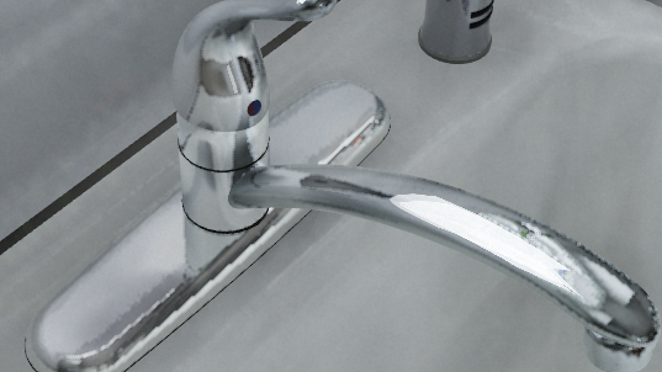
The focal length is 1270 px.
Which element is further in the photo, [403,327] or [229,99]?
[403,327]

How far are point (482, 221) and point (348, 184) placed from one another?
3.09 inches

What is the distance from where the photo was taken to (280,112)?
70.6 centimetres

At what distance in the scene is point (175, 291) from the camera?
2.013 ft

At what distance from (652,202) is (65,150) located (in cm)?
37.8

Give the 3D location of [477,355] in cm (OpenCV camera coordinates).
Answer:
(9.5, 11.0, 82.5)

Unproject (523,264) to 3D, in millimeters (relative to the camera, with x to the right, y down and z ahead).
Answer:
(69, 28, 455)

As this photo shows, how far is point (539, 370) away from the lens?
2.767 ft

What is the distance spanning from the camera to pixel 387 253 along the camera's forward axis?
685mm

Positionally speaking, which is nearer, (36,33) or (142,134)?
(36,33)

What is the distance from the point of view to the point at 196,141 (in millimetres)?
598

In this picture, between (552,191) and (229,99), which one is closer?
(229,99)

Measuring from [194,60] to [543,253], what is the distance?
19.6 cm

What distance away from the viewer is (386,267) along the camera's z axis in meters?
0.691

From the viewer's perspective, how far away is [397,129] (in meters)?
0.719

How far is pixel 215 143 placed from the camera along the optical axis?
1.954 feet

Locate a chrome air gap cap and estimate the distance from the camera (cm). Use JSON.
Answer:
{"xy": [469, 19], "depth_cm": 74.1}

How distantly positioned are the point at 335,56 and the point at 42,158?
18.5 cm

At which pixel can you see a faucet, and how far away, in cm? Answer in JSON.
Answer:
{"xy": [72, 344], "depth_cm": 59.1}
